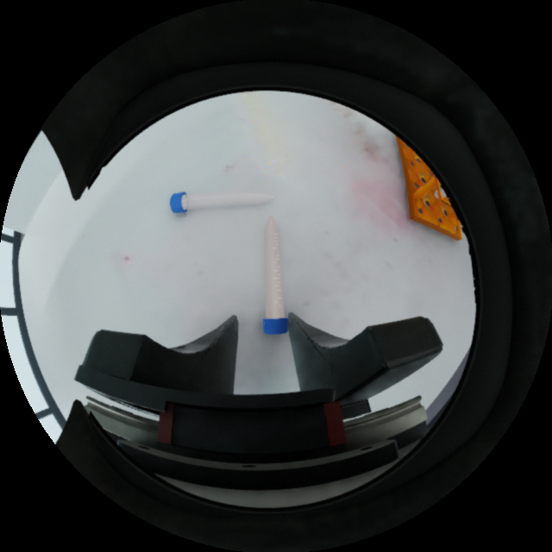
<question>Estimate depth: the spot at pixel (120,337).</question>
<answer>~0.033 m</answer>
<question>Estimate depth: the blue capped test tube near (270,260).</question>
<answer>~0.157 m</answer>
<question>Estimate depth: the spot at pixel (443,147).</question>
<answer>~0.010 m</answer>
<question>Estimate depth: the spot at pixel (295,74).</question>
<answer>~0.010 m</answer>
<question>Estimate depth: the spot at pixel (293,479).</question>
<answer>~0.016 m</answer>
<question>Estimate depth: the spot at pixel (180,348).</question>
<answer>~0.069 m</answer>
